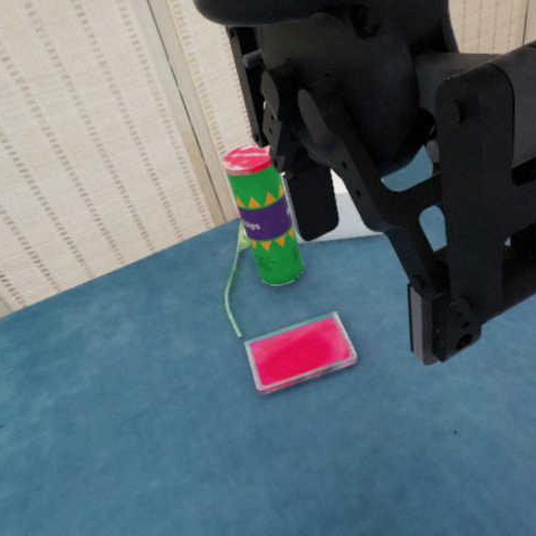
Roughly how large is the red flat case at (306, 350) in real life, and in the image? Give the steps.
Actual size ≈ 13.0 cm
Endpoints: (251, 369), (348, 336)
Size in the image = √((348 - 251)² + (369 - 336)²) = 102 px
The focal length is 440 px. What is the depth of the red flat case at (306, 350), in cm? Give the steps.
Depth = focal length × actual size / size in the image = 440 × 13.0 / 102 = 56.1 cm
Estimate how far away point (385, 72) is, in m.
0.098
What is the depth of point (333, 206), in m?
0.217
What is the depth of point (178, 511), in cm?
44.4
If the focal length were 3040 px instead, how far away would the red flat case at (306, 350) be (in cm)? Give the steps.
Depth = focal length × actual size / size in the image = 3040 × 13.0 / 102 = 387.5 cm
